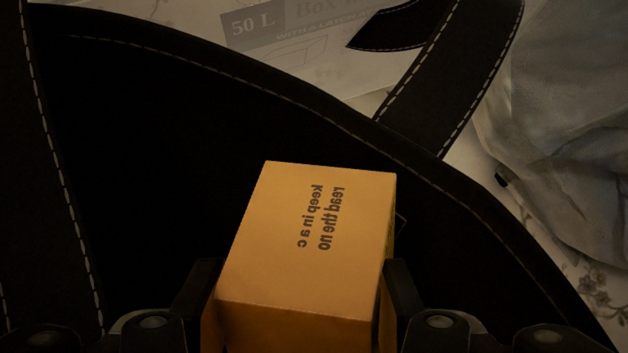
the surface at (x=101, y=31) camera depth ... 19 cm
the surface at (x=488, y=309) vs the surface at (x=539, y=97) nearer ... The surface at (x=488, y=309)
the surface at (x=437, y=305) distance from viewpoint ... 23 cm
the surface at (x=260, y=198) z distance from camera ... 16 cm
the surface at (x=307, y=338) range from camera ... 15 cm
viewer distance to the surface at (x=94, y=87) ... 22 cm
